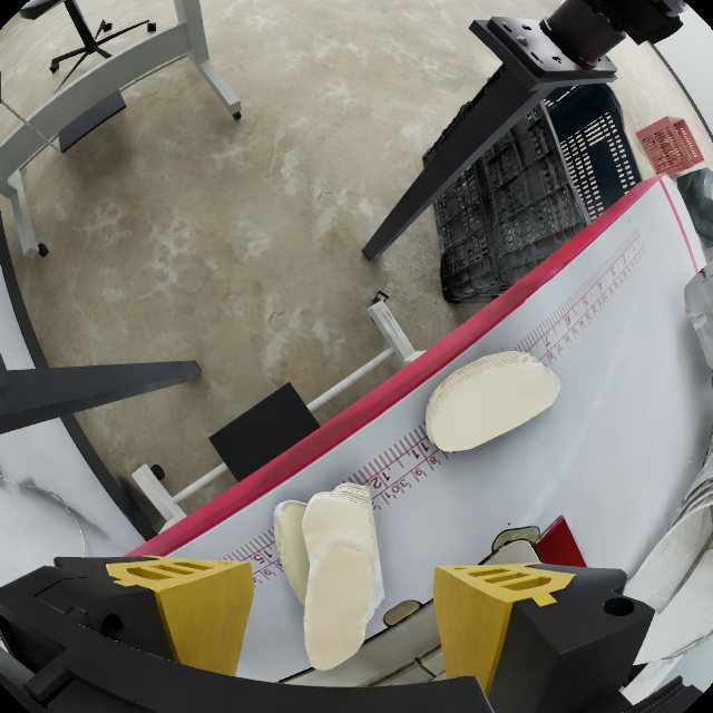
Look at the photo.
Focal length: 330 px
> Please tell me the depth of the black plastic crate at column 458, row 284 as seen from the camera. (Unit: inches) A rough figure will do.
approx. 37 inches
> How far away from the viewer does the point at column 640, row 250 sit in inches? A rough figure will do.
approx. 8 inches
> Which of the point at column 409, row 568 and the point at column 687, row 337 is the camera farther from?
the point at column 687, row 337
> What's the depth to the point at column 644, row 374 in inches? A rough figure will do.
approx. 8 inches
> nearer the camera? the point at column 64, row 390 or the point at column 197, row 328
the point at column 64, row 390
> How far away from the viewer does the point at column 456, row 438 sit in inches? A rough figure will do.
approx. 6 inches
